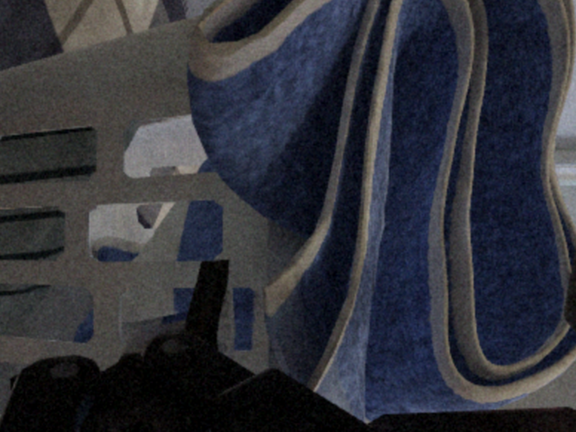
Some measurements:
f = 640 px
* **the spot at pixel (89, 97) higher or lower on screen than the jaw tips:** higher
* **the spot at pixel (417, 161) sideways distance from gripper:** 23 mm right
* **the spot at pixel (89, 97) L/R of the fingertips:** left
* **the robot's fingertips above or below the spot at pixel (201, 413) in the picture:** above
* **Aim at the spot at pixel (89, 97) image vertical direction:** up
